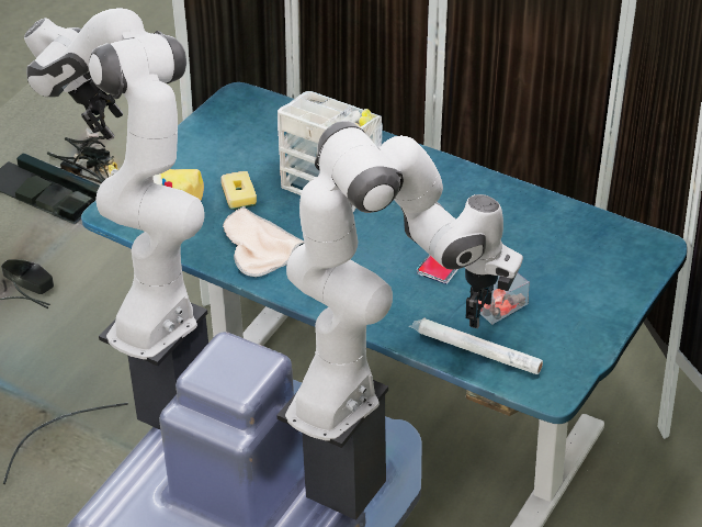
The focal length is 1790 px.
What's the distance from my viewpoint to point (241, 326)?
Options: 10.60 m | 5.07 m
5.07 m
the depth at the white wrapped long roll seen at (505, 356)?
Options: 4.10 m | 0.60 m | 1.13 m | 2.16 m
4.10 m
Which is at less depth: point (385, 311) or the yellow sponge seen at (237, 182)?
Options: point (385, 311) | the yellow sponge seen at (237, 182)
point (385, 311)
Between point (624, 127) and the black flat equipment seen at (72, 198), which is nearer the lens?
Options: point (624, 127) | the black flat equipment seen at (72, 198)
point (624, 127)
